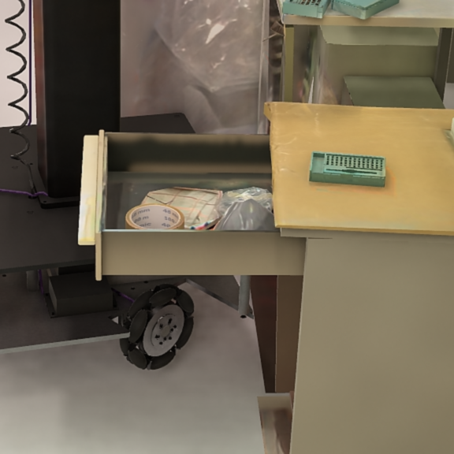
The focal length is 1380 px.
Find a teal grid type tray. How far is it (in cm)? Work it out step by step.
Location: (304, 9)
Endpoints: (282, 9), (327, 9)
Span in the image = 327 - 282 = 45 px
Real span ≈ 7.9 cm
Distance = focal length * real span / span in the image = 1380 * 7.9 / 45 = 242.3 cm
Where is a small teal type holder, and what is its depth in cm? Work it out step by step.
Location: (364, 173)
Endpoints: (309, 166), (385, 172)
Span in the image = sqrt((385 - 309)^2 + (172 - 166)^2) = 76 px
Real span ≈ 11.9 cm
Distance = focal length * real span / span in the image = 1380 * 11.9 / 76 = 216.1 cm
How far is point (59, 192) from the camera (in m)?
2.61
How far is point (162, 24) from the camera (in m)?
3.00
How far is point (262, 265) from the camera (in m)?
2.12
